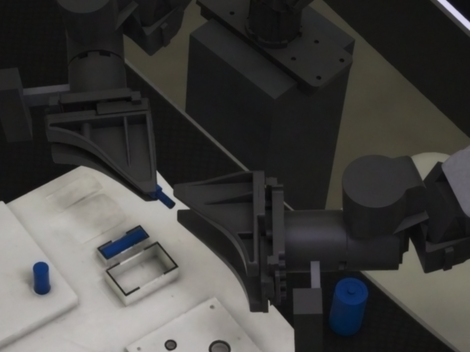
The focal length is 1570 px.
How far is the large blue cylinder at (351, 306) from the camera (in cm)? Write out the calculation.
True size ≈ 3.3 cm
Endpoints: (332, 303), (364, 309)
Apparent size = sqrt((364 - 332)^2 + (309 - 303)^2) = 33 px
Distance from the camera = focal length * true size / apparent size = 1570 * 3.3 / 33 = 157.0 cm
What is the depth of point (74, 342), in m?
1.59
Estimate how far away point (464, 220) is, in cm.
140.0
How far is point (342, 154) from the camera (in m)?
2.73
